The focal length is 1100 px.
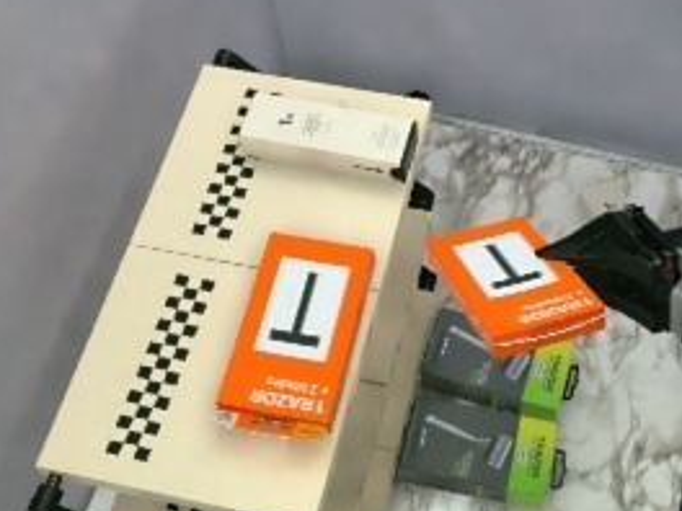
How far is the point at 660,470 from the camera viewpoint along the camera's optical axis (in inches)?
53.86

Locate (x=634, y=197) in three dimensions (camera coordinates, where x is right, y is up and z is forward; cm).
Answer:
(42.8, 8.5, 157.3)

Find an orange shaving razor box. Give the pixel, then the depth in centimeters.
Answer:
[494,261], 98.7 centimeters

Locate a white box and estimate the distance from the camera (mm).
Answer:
(396, 138), 1080 mm

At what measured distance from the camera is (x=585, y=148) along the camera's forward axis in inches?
64.58

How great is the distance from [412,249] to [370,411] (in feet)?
0.680

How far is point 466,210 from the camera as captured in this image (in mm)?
1587

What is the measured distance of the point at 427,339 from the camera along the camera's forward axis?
1490 millimetres

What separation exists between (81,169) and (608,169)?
783 mm

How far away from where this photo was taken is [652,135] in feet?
5.321

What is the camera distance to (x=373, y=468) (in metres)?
1.377

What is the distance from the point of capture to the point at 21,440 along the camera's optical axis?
3.986 feet

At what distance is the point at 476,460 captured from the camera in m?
1.343

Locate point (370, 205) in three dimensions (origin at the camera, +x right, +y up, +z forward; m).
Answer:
(0.031, 0.050, 1.085)
